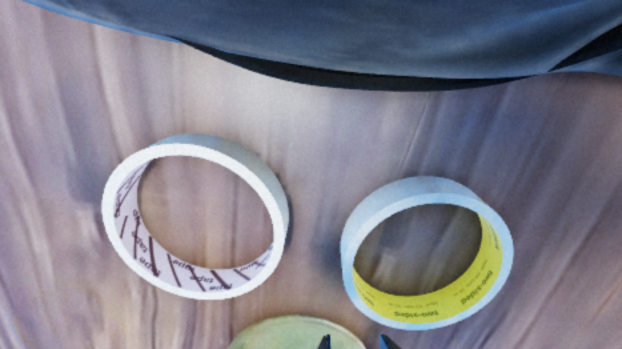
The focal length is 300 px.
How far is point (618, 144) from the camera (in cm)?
16.3
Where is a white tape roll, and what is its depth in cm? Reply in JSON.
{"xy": [476, 296], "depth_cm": 18.3}
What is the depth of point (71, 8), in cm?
9.3
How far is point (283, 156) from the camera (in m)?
0.167
